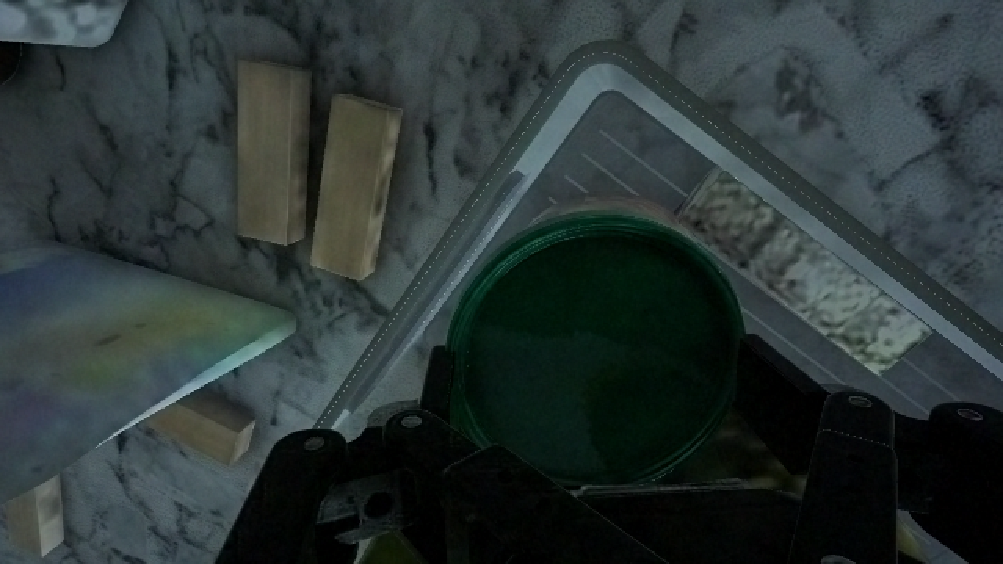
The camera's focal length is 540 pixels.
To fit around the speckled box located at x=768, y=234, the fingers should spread 0.024 meters.
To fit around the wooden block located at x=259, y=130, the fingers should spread 0.028 meters.
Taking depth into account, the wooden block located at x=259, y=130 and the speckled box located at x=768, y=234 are 0.204 meters apart.
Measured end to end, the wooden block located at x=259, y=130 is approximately 0.075 meters.
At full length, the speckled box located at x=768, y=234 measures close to 0.098 meters.
